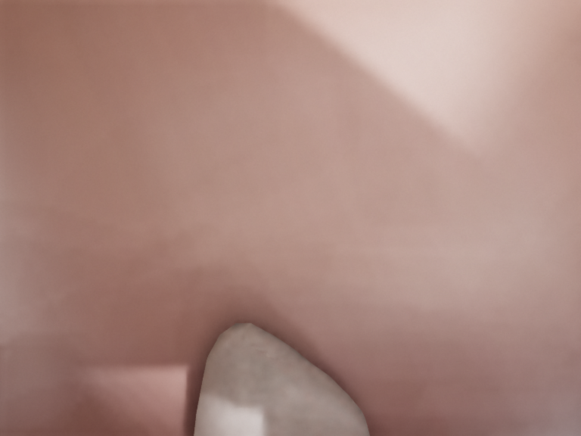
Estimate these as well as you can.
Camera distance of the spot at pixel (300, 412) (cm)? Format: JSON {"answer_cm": 11.9}
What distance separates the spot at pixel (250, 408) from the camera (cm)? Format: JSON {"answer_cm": 11.7}
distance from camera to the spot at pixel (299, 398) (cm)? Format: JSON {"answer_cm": 11.9}
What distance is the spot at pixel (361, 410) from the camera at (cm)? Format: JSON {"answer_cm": 12.8}
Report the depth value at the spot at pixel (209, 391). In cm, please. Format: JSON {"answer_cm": 12.1}
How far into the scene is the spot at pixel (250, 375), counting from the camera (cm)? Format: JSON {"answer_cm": 11.8}
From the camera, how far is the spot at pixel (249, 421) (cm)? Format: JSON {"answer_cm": 11.7}
